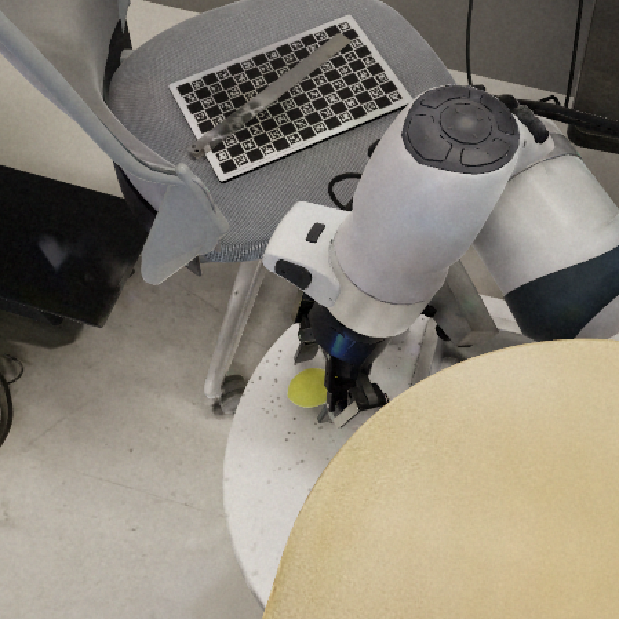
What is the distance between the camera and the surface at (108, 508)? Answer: 1252 millimetres or so.
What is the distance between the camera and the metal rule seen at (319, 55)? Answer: 1068 millimetres or so.
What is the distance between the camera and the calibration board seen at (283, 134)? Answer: 1004 millimetres or so.
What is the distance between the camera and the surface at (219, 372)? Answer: 1255 millimetres or so.
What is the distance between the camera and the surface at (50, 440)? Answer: 1319 millimetres or so.
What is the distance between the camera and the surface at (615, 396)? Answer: 265 millimetres or so.
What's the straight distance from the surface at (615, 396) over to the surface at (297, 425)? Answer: About 465 millimetres apart.
